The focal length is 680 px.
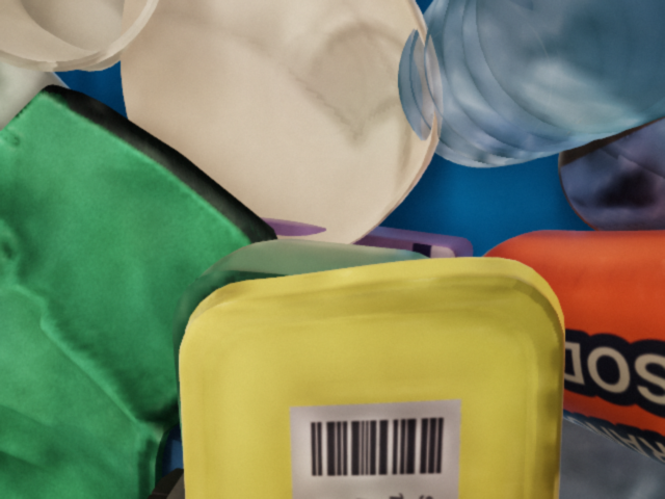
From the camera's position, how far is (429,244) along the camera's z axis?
0.214 m

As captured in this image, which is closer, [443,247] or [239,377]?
[239,377]

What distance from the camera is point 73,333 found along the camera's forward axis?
22.4cm

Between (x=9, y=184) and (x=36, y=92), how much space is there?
0.120ft

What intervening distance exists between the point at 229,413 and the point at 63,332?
0.374 feet

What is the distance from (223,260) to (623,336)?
0.084 m

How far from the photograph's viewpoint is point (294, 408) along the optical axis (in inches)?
5.13

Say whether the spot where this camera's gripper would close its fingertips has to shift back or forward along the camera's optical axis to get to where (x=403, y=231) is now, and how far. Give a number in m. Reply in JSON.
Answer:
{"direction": "forward", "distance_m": 0.054}

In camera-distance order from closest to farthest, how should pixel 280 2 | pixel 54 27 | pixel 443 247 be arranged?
pixel 443 247 → pixel 280 2 → pixel 54 27

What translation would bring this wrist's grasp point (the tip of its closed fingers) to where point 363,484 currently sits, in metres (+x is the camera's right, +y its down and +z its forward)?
(0.001, -0.013, -0.049)

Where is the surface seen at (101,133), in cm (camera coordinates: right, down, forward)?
(-8.1, -4.1, 23.8)

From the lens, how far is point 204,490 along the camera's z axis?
0.137m

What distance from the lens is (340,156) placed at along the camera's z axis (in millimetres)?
243

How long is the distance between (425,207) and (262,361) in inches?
4.88

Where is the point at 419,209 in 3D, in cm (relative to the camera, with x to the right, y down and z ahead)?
(3.0, -1.4, 23.9)

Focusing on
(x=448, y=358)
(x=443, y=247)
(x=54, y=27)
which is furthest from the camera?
(x=54, y=27)

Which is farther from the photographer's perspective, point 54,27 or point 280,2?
point 54,27

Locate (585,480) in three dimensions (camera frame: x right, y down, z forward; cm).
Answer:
(7.6, 6.9, 20.3)

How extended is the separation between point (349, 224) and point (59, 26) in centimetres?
14.3

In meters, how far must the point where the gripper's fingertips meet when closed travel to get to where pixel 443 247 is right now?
0.074

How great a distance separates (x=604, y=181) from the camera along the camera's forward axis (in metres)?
0.176

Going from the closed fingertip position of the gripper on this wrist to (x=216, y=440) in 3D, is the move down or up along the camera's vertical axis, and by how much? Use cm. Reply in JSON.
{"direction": "up", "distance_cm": 2.1}

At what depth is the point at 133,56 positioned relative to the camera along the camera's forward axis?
235 millimetres

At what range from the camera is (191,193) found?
220 millimetres

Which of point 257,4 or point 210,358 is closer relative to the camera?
point 210,358

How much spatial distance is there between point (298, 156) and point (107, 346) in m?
0.095

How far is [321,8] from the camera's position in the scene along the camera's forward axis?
0.766ft
